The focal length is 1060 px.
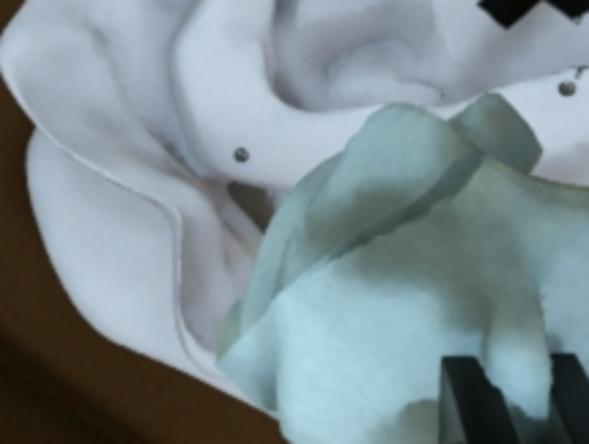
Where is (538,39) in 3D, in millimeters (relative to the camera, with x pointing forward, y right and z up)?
(442, 101, 75)

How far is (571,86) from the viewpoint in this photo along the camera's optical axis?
0.400 meters

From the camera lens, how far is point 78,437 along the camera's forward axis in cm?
68.0

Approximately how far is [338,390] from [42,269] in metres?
0.448

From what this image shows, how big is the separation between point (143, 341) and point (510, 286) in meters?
0.405

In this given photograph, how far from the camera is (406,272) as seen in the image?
17.1 cm

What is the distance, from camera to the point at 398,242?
0.171 metres

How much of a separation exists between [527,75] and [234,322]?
0.883ft

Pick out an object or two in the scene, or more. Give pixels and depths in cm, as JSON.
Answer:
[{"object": "pale green clothing", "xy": [343, 346], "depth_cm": 18.7}]

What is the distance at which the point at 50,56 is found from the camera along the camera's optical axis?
434 millimetres

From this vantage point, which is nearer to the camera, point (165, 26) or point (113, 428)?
point (165, 26)

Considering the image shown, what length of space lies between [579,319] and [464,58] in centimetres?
29.7

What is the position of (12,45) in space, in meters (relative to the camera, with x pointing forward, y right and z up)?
(0.422, -0.108, 0.067)

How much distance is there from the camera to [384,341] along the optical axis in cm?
18.0

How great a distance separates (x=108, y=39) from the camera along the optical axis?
0.456m

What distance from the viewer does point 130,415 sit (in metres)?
0.674
